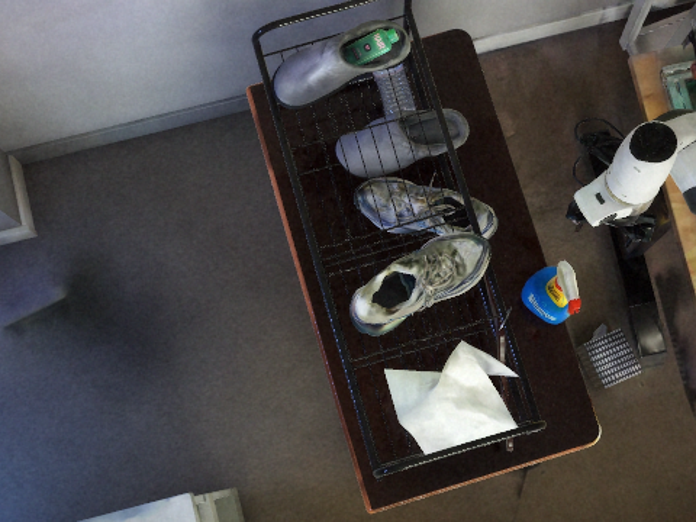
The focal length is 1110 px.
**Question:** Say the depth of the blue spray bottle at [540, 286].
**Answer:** 7.0 ft

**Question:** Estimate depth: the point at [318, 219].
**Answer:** 7.5 ft

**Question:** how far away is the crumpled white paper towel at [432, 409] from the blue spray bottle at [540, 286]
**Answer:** 1.3 ft

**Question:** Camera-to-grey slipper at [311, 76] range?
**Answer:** 6.4 ft

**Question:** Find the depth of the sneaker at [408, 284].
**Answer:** 6.2 ft

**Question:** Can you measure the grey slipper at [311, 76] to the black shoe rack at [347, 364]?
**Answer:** 1.7 ft

